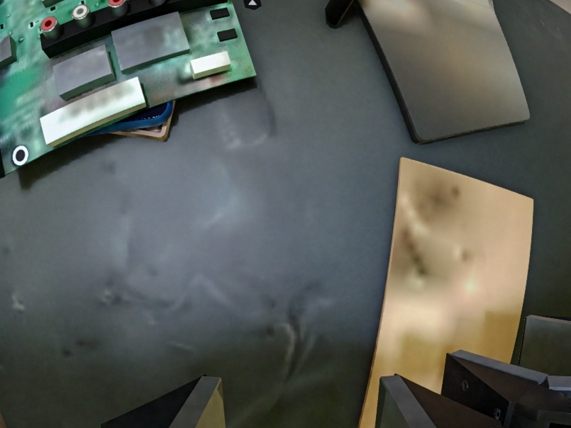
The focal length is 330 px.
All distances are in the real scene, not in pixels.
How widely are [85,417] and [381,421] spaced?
0.508 feet

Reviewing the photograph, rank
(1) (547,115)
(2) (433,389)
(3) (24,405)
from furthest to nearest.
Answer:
(1) (547,115) → (2) (433,389) → (3) (24,405)

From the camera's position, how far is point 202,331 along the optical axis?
147 millimetres

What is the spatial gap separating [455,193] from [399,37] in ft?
0.329

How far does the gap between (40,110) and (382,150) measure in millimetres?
172

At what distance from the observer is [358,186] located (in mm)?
167

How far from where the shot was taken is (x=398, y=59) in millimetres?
167

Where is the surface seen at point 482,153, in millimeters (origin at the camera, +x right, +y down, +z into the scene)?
(131, -42, 188)

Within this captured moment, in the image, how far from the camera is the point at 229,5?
0.448 feet

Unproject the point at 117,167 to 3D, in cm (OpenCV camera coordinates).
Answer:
(-8.1, -2.3, 14.2)

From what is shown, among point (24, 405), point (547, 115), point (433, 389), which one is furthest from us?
point (547, 115)

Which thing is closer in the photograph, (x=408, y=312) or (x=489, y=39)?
(x=408, y=312)

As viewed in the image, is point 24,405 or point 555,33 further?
point 555,33

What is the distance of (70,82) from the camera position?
11.0cm

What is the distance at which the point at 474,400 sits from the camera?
0.074 meters

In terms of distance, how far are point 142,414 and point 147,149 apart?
0.118m

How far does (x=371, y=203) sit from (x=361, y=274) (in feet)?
0.125

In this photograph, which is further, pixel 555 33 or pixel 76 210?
pixel 555 33

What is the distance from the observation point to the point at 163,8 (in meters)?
0.119

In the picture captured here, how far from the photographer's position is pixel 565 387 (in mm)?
56

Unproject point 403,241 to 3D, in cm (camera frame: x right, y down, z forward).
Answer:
(6.4, 1.5, 16.7)

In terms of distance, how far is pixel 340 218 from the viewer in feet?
0.538

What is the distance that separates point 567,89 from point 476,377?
324 mm
